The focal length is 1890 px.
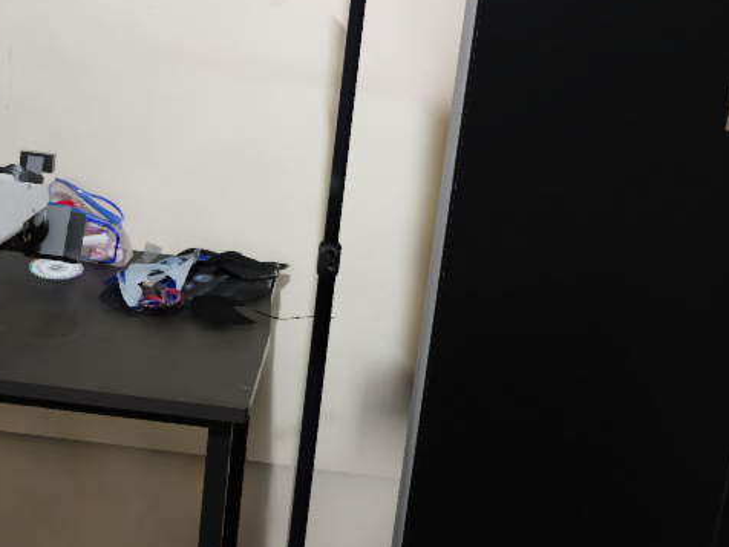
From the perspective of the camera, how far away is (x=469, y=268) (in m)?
2.325

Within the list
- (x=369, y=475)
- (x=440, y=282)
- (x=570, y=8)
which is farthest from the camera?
(x=369, y=475)

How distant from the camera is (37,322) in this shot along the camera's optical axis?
8.488 feet

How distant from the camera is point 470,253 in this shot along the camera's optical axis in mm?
2317

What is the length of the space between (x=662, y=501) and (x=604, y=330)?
25.8 centimetres

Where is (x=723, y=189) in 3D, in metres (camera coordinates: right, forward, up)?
(0.432, 2.269, 0.101)

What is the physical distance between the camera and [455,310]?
234.8cm

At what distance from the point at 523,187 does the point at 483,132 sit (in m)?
0.085

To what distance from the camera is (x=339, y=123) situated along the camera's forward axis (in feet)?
8.379

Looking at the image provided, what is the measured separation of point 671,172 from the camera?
226.3 cm

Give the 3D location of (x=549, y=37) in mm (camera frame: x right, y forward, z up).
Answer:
(215, 2204, 275)

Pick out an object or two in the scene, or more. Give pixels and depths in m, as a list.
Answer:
- clear pouch (111,227): 2.752 m
- black crumpled material (212,293): 2.714 m

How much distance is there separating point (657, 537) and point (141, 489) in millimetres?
942

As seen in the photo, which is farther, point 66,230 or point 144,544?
point 144,544

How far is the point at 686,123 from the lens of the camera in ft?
7.344

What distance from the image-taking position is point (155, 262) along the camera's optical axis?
9.237 feet

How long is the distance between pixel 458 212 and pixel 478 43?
21.3 centimetres

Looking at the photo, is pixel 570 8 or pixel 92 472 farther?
pixel 92 472
